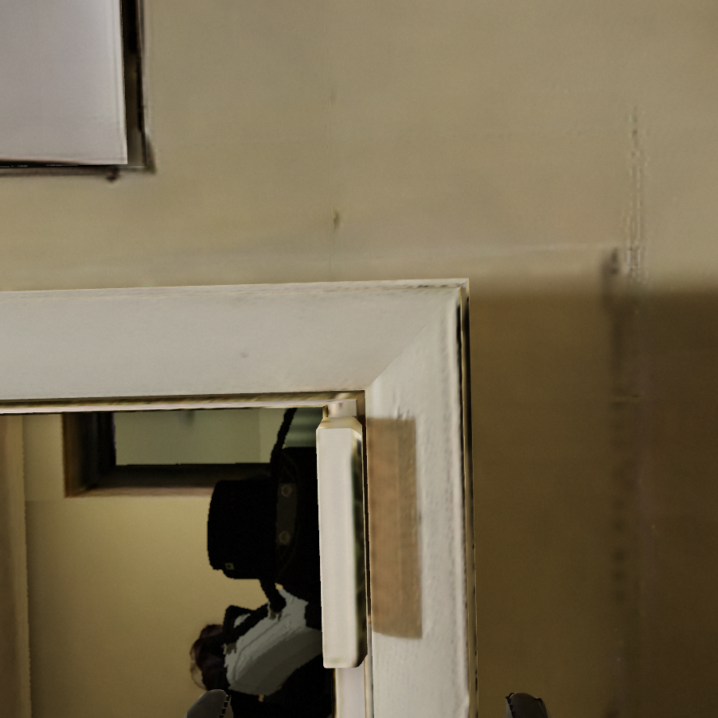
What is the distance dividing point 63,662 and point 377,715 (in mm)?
83

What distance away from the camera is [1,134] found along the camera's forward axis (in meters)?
0.247

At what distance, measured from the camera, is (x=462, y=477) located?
0.464 ft

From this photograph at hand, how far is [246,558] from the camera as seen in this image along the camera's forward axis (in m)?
0.152

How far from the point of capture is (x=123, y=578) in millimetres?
153

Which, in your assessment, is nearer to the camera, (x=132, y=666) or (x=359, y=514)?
(x=359, y=514)

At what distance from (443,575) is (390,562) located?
0.043ft

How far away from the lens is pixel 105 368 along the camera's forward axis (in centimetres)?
14.3

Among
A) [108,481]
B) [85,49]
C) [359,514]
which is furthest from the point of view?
[85,49]

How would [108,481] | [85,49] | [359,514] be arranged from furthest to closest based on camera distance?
1. [85,49]
2. [108,481]
3. [359,514]

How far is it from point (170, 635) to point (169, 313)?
0.276 feet

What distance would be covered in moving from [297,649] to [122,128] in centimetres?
21.2

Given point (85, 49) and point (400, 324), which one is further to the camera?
point (85, 49)

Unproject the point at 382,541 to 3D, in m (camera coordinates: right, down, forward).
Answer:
(0.006, 0.045, 0.144)

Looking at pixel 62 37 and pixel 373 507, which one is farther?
pixel 62 37

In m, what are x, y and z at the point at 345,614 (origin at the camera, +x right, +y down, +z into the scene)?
(-0.003, 0.057, 0.130)

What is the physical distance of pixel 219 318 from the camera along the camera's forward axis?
14.1 cm

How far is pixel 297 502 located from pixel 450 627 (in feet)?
0.158

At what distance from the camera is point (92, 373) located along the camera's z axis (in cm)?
14.3

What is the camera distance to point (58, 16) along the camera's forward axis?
0.803 ft

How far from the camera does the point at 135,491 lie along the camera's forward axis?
15.2cm

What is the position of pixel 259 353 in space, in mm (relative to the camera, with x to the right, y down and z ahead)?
(-24, -1, 141)

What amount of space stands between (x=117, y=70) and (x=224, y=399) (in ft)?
0.574
